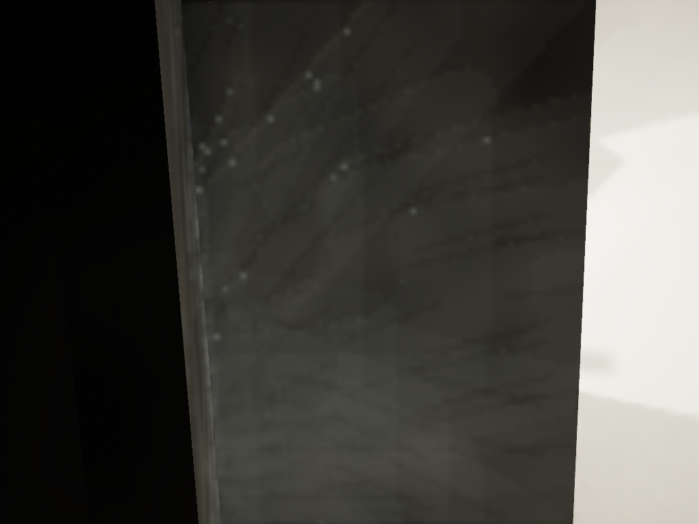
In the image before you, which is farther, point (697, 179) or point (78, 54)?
point (697, 179)

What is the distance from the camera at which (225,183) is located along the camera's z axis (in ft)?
10.14

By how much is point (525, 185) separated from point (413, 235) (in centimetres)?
15.7

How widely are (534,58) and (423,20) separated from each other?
148 mm

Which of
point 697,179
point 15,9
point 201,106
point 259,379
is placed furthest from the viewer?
point 697,179

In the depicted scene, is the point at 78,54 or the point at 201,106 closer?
the point at 78,54

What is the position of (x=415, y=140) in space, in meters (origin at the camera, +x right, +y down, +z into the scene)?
(0.081, -0.150, 3.067)

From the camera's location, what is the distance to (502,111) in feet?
10.00

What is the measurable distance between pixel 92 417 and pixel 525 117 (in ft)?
2.95

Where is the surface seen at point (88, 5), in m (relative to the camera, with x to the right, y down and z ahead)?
(-0.218, -0.214, 2.074)

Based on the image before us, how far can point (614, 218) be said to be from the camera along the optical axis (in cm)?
476.6

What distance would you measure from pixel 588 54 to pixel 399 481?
72.4 cm

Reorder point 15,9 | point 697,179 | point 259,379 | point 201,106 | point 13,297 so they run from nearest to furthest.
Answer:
point 15,9, point 13,297, point 201,106, point 259,379, point 697,179

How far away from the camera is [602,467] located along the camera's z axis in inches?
166.04

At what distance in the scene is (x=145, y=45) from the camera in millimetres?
2101

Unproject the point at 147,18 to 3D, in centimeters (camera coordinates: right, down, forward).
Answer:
(-17.0, -20.5, 208.5)

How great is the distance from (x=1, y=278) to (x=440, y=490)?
51.30 inches

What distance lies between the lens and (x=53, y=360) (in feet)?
7.57

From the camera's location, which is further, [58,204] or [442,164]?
[442,164]

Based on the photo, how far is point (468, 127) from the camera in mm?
3060

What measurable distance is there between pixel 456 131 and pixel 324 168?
0.558ft

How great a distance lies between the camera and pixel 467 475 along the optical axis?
134.62 inches

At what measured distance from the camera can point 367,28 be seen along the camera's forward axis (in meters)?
2.96
